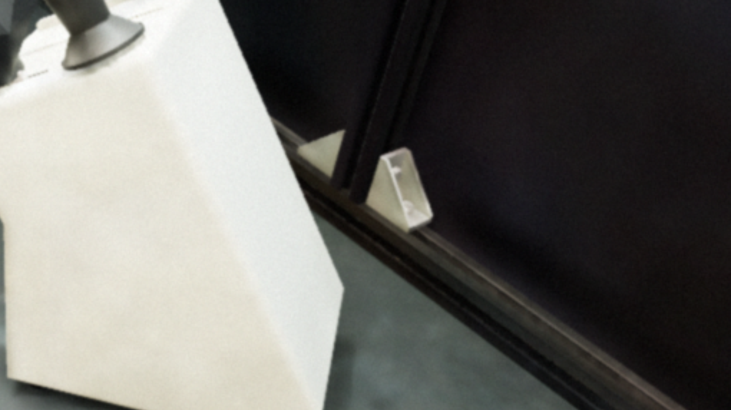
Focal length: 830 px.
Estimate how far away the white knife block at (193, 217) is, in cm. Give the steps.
True span ≈ 10.3 cm
Edge pixels: (5, 287), (296, 179)
Apparent span = √((296 - 5)² + (287 - 179)²) = 310 px
Depth = focal length · true span / apparent span = 830 · 10.3 / 310 = 27.6 cm
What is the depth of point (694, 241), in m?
0.329
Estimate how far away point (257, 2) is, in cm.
43.6
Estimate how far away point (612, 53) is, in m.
0.326
